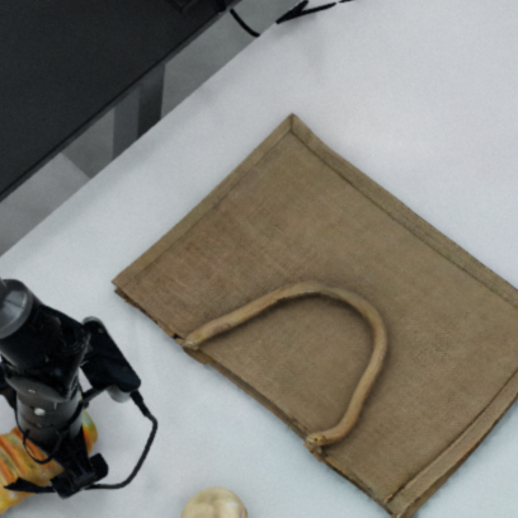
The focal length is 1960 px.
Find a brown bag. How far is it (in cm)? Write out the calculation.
Pixel: (377, 281)
Opposite edges: (204, 197), (491, 431)
Span in pixels = √((491 − 204)² + (431 − 197)²) = 370 px
Real span ≈ 39.3 cm
Depth = focal length × real span / span in pixels = 1960 × 39.3 / 370 = 208.2 cm
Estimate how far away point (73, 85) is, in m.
2.08
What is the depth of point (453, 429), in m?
2.01
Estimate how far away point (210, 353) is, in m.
2.02
